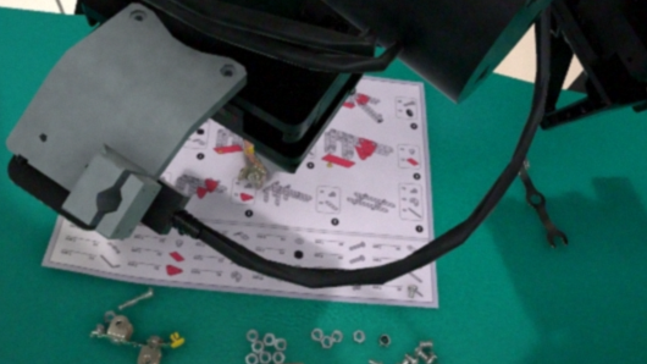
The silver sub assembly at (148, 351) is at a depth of 29.0 centimeters.
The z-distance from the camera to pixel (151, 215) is 19.3 centimeters.
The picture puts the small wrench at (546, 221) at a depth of 37.2 centimeters.
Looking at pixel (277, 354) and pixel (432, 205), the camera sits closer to pixel (277, 354).
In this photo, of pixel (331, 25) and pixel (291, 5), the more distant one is pixel (331, 25).
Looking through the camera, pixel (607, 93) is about 24.9 centimeters away.
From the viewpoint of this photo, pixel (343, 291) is 33.3 centimeters away.
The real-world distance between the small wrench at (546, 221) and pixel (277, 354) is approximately 19.7 centimeters.
